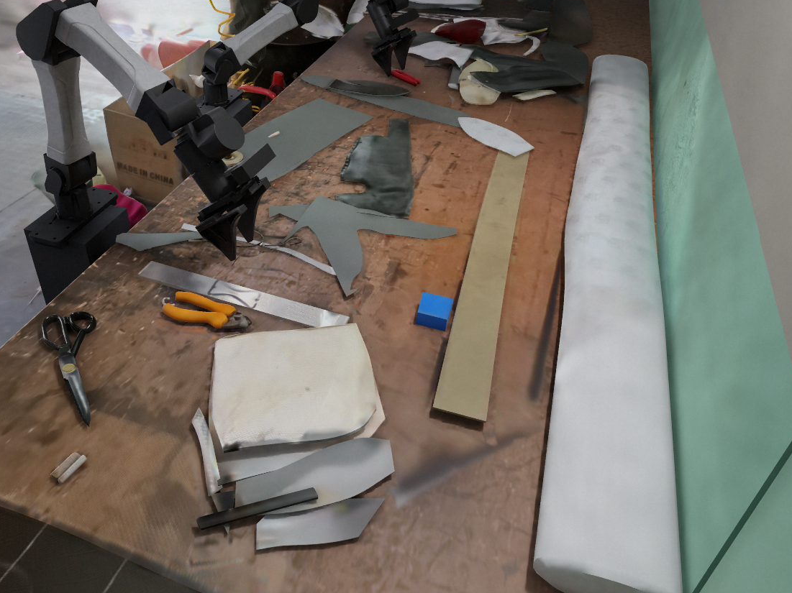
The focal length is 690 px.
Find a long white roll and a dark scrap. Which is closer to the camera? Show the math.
Long white roll: pixel (624, 384), depth ≈ 98.4 cm
Dark scrap: pixel (525, 76), depth ≈ 200.3 cm
Comparison: 98.4 < 200.3
Closer: long white roll
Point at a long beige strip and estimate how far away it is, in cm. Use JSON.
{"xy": [460, 389], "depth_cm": 103.0}
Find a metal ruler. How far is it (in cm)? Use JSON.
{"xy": [283, 307], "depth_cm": 118.2}
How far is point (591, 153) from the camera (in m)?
1.587
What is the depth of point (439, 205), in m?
1.486
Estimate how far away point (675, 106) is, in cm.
157.1
